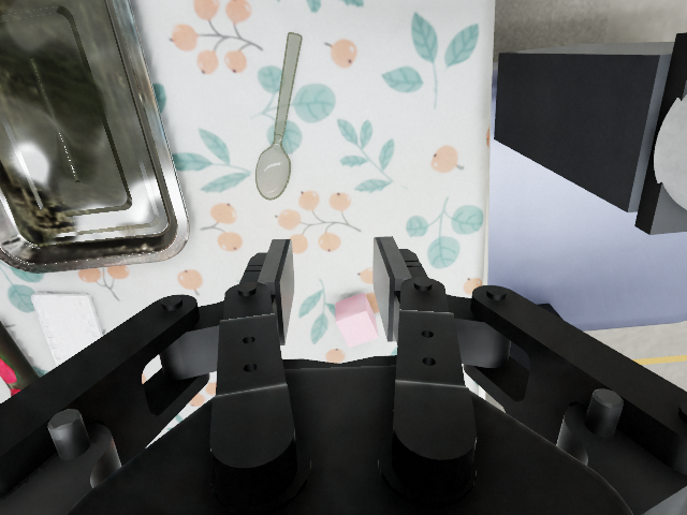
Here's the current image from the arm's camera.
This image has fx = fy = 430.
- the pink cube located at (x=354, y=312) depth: 420 millimetres.
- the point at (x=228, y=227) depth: 413 millimetres.
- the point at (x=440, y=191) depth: 402 millimetres.
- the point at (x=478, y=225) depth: 419 millimetres.
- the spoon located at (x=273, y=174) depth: 390 millimetres.
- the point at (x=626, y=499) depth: 68 millimetres.
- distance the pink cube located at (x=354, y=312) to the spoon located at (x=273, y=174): 153 millimetres.
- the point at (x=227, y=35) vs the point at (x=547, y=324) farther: The point at (x=227, y=35).
